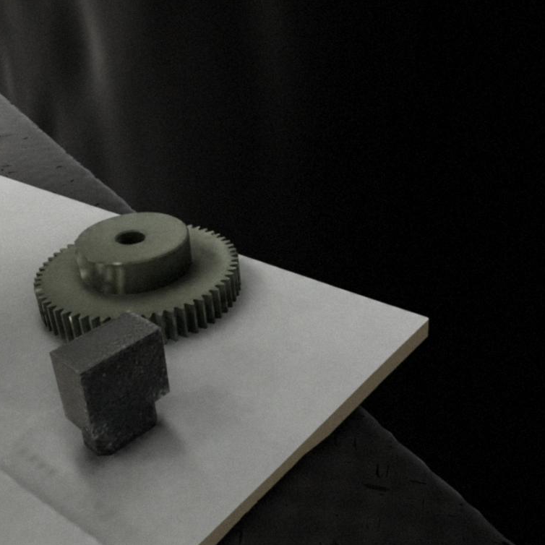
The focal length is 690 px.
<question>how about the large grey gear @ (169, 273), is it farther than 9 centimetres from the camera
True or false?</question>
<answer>True</answer>
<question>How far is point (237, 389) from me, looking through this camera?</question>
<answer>17.3 centimetres</answer>
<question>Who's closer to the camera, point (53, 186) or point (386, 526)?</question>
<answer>Point (386, 526)</answer>
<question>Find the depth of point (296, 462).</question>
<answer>15.5 centimetres</answer>
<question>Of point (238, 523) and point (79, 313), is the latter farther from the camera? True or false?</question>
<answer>True</answer>
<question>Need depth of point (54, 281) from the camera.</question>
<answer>20.7 centimetres</answer>
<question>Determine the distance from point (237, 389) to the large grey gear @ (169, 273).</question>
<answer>4.5 centimetres</answer>
